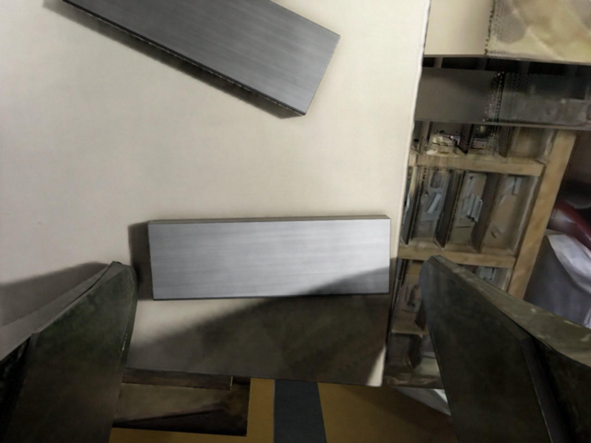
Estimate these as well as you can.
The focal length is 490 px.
Tell me which is closer to the gripper: point (57, 212) or point (222, 174). Tell me briefly. From the fingertips, the nearer of point (57, 212) and point (222, 174) is point (222, 174).
Does the end effector need a leftward or rightward shift to align with point (445, 156)? Tell me briefly. To reach point (445, 156), the hand has to go right.
Along the approach axis only, how far from the fingertips to point (445, 156) (centimeters)? Tell me briefly. Looking down the gripper's axis, the fingertips are behind point (445, 156) by 25.1cm.
